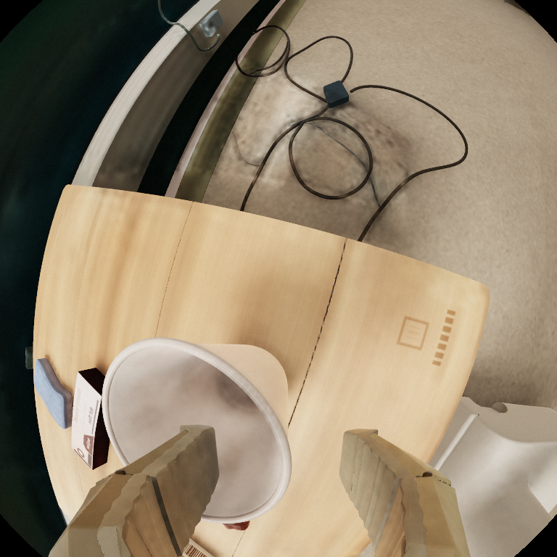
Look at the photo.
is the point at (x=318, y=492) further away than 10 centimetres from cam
yes
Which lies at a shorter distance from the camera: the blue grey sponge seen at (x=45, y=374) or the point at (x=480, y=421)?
The blue grey sponge seen at (x=45, y=374) is closer.
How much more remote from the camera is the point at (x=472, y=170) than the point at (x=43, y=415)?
My estimate is 30.4 centimetres.
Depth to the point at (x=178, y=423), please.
That's 14.7 centimetres.
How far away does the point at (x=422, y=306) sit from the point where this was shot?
Estimated at 18.7 centimetres.
